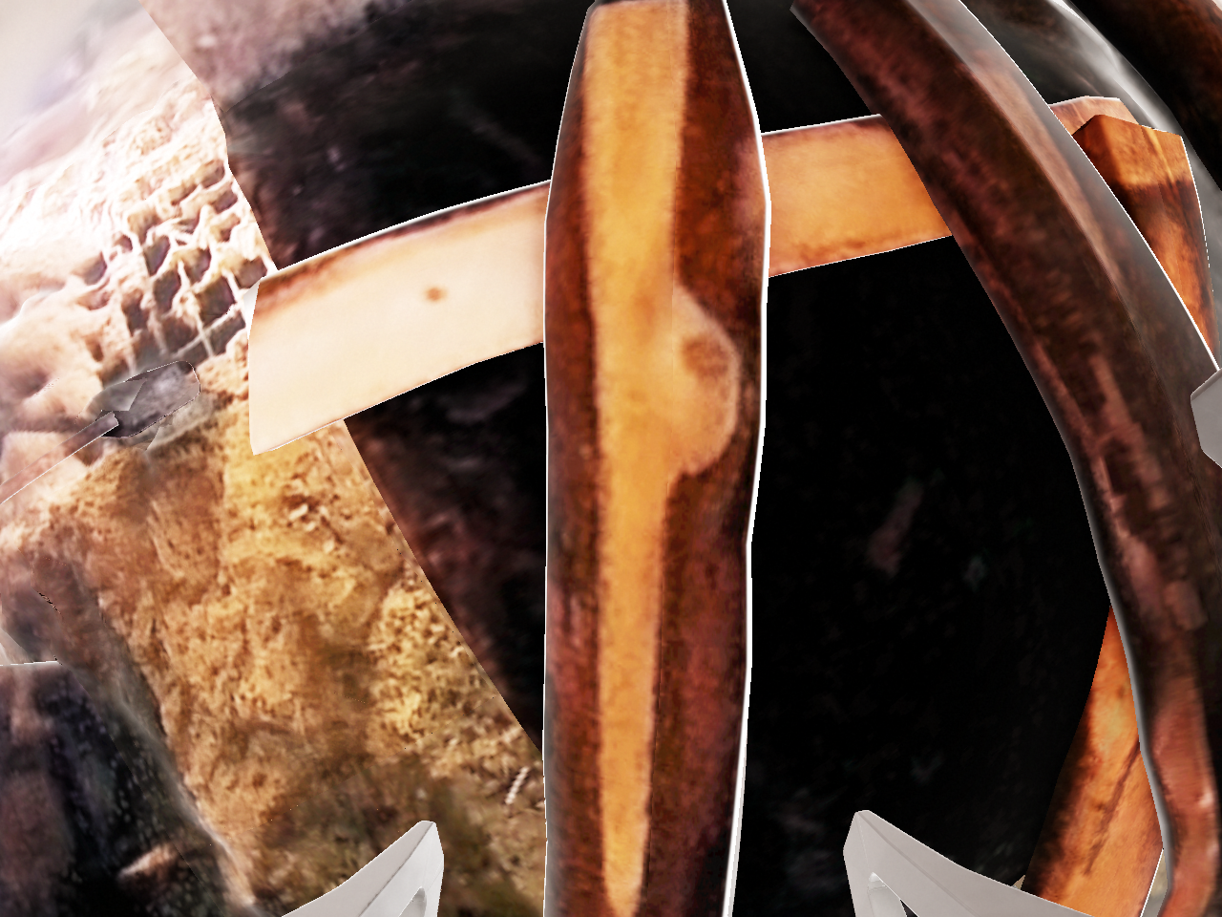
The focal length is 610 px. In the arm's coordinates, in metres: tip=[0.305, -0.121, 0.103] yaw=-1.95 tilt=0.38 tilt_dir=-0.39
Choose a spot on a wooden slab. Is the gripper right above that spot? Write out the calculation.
Wooden slab: pixel (635, 417)
Where the gripper would land: (636, 760)
Offset right in the image ≈ -0.002 m
Offset up in the image ≈ 0.104 m
Image right, in the arm's axes = (cos(yaw), sin(yaw)) = (cos(-1.95), sin(-1.95)) = (-0.370, -0.929)
Image up, in the arm's axes = (-sin(yaw), cos(yaw)) = (0.929, -0.370)
Move = offset right × image right + offset up × image up = -0.002 × (-0.370, -0.929) + 0.104 × (0.929, -0.370) = (0.097, -0.037) m
Target = tip + move = (0.305, -0.121) + (0.097, -0.037) = (0.402, -0.158) m
Length of the move = √(0.097² + (-0.037)²) = 0.104 m
Lined up (within 0.02 m)? 0.104 ≥ 0.02, so no
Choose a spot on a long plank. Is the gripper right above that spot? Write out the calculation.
Long plank: pixel (333, 319)
Where the gripper would land: (636, 760)
Offset right in the image ≈ -0.110 m
Offset up in the image ≈ 0.147 m
Image right, in the arm's axes = (cos(yaw), sin(yaw)) = (cos(-1.95), sin(-1.95)) = (-0.370, -0.929)
Image up, in the arm's axes = (-sin(yaw), cos(yaw)) = (0.929, -0.370)
Move = offset right × image right + offset up × image up = -0.110 × (-0.370, -0.929) + 0.147 × (0.929, -0.370) = (0.177, 0.048) m
Target = tip + move = (0.305, -0.121) + (0.177, 0.048) = (0.482, -0.073) m
Length of the move = √(0.177² + 0.048²) = 0.183 m
Lined up (within 0.02 m)? 0.183 ≥ 0.02, so no
